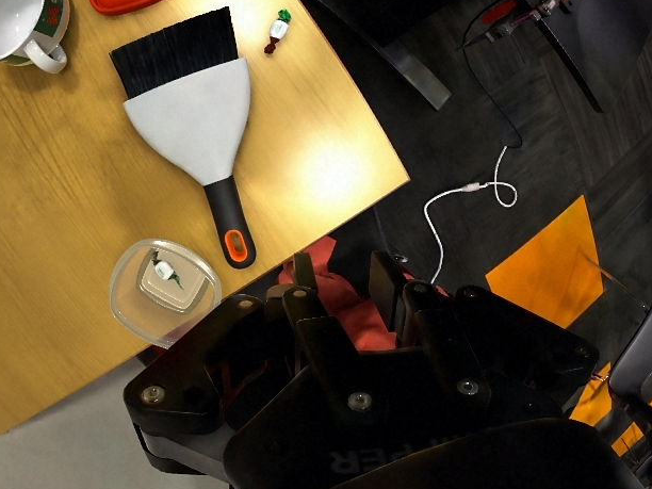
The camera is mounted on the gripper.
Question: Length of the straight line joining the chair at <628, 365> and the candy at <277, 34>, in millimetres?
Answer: 1702

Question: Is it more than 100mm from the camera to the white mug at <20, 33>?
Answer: yes

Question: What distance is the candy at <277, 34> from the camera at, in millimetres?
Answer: 359

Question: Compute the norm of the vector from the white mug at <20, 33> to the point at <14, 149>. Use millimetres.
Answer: 154

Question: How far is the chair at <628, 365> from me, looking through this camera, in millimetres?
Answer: 1132

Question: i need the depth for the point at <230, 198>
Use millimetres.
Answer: 391

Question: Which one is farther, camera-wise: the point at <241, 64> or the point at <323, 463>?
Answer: point at <241, 64>

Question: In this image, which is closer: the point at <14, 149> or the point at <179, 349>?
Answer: point at <179, 349>

